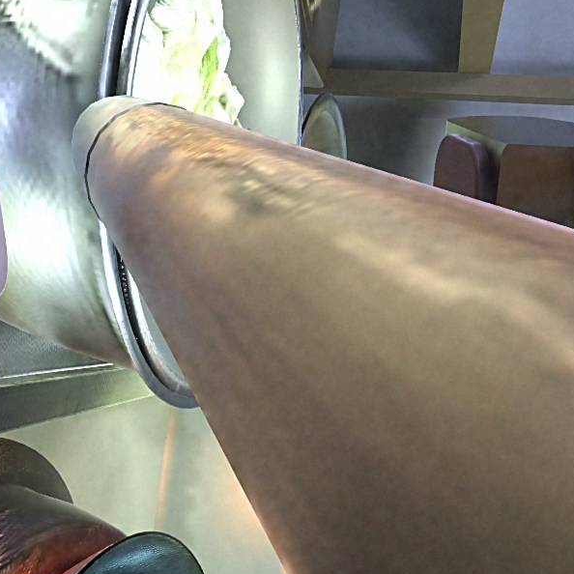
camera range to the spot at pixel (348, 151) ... 104.6 cm
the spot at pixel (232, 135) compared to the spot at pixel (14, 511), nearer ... The spot at pixel (232, 135)
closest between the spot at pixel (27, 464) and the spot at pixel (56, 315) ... The spot at pixel (56, 315)
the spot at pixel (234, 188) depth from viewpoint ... 6.8 cm
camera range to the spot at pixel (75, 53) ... 27.6 cm
